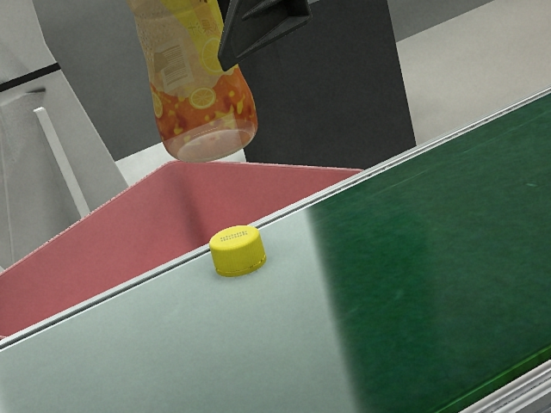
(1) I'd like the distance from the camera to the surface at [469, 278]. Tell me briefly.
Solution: Maybe 69.6 cm.
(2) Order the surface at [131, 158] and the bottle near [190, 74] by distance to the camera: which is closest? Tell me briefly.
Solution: The bottle near [190, 74], I think.
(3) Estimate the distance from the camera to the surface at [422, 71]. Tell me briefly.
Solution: Approximately 165.1 cm.
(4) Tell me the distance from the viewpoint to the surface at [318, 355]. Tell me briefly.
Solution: 65.8 cm.
